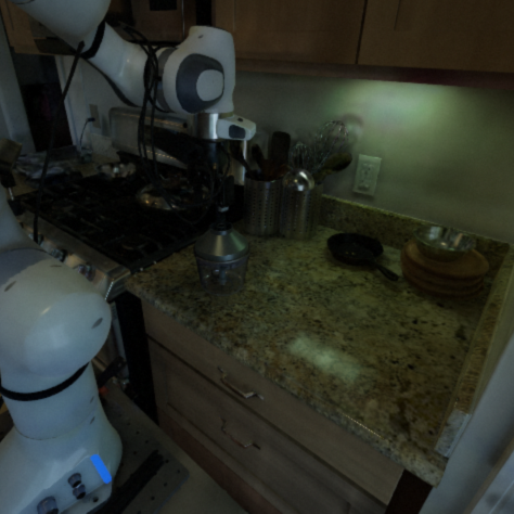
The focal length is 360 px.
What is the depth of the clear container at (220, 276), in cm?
87.2
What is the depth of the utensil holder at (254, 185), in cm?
114.0
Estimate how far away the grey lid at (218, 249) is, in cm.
87.4
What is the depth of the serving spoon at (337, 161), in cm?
96.0
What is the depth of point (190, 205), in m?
0.633
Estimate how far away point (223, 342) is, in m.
0.757
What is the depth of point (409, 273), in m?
0.915
